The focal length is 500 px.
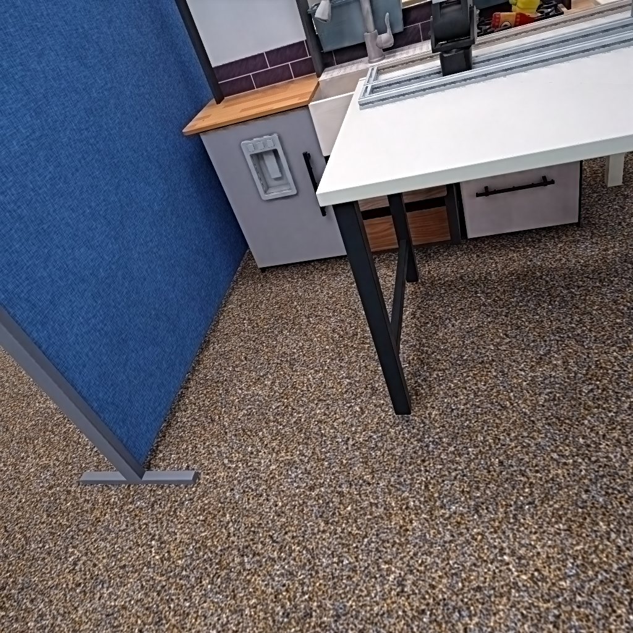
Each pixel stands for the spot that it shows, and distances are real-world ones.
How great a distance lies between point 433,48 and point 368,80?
0.165 meters

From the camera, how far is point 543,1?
1317 millimetres

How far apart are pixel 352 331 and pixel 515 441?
1.752ft

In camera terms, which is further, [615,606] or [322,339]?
[322,339]

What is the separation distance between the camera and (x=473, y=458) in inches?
39.05

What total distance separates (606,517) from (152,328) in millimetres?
1049

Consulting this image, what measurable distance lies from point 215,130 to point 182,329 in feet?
1.878

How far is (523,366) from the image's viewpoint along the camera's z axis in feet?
3.697

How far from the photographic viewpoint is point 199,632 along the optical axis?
0.890 metres

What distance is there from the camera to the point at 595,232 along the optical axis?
140.7cm

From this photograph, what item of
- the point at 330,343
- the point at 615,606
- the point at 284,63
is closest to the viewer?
the point at 615,606

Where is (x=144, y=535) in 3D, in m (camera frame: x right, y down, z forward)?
(-0.369, 0.470, 1.078)

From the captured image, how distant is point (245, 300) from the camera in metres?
1.660

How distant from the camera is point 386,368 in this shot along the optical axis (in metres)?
1.031

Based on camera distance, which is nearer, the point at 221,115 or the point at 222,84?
the point at 221,115

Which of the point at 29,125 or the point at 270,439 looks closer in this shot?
the point at 29,125

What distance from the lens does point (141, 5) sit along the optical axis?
138.2 centimetres

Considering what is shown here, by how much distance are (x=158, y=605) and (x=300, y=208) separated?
1095 mm

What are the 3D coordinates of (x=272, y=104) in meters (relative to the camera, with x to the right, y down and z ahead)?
(-0.120, -0.586, 1.387)

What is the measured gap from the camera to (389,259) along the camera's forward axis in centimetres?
159.8

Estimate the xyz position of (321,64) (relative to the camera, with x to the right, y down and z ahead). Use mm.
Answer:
(14, -742, 1481)

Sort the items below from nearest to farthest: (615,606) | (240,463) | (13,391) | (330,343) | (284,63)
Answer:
(615,606) < (240,463) < (330,343) < (284,63) < (13,391)

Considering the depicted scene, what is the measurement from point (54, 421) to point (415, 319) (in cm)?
107.8
